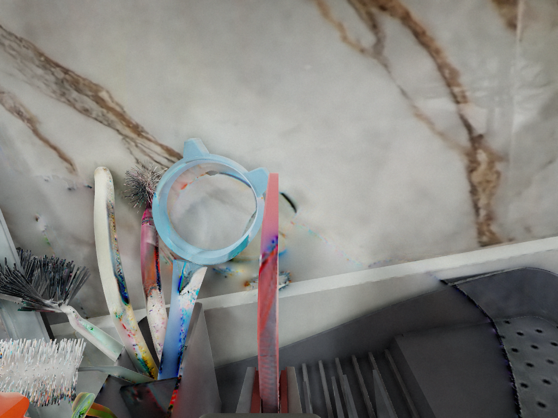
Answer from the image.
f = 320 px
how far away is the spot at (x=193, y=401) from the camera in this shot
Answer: Approximately 26.1 cm
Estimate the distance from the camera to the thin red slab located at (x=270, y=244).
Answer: Approximately 11.6 cm
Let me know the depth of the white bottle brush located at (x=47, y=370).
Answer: Approximately 21.5 cm
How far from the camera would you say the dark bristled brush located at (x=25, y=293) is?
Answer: Approximately 28.4 cm
